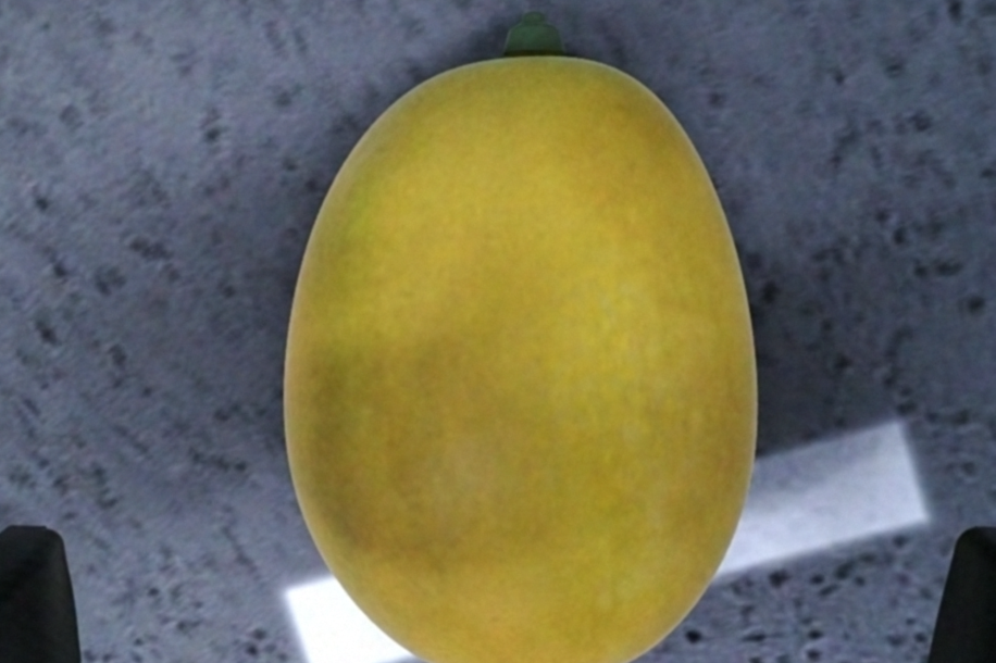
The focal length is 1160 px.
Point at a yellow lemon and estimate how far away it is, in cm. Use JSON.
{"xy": [517, 255], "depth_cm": 13.2}
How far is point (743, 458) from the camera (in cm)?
15.0
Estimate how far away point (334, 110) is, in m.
0.190
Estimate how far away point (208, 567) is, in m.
0.204
